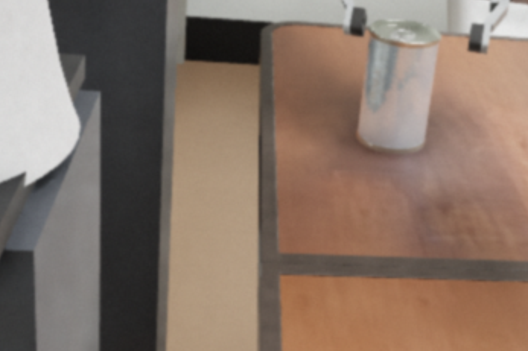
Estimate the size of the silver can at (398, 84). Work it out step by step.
Real size ≈ 10.3 cm
Edges: (390, 153), (406, 20)
Size in the image = √((406 − 390)² + (153 − 20)²) = 134 px
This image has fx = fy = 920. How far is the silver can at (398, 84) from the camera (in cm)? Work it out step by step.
Depth = focal length × real size / size in the image = 920 × 10.3 / 134 = 70.7 cm
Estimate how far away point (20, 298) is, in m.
0.32
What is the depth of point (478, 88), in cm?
83.3
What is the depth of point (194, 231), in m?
1.93
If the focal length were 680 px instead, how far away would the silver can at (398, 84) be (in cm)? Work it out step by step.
Depth = focal length × real size / size in the image = 680 × 10.3 / 134 = 52.3 cm
